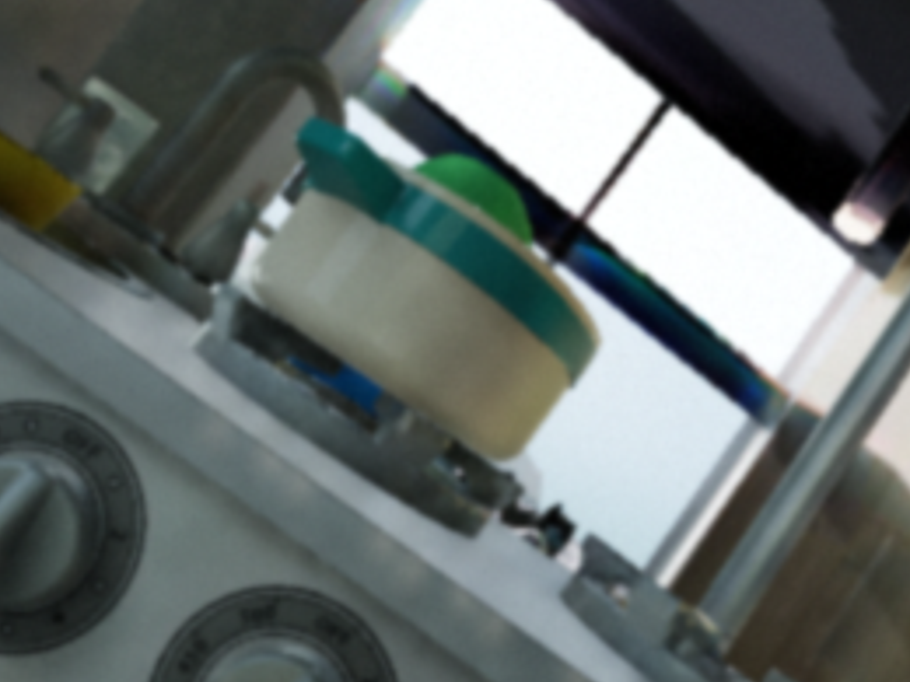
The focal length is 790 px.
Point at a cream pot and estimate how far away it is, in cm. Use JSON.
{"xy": [418, 320], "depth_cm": 23.6}
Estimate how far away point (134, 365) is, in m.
0.184
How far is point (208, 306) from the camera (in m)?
0.398
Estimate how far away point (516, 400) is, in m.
0.258
